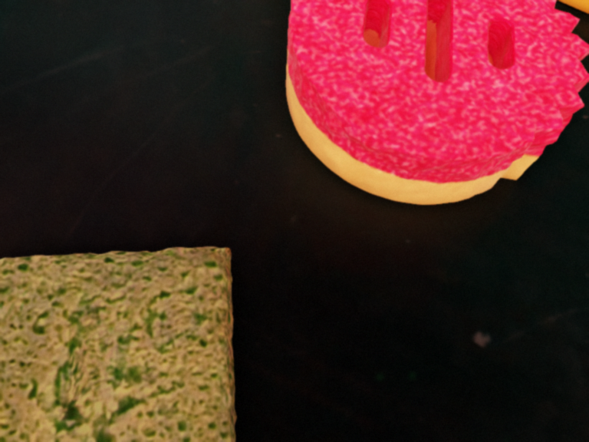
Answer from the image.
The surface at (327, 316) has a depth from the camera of 20.1 cm.
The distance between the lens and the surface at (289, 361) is 19.4 cm.
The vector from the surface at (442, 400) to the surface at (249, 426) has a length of 6.2 cm.
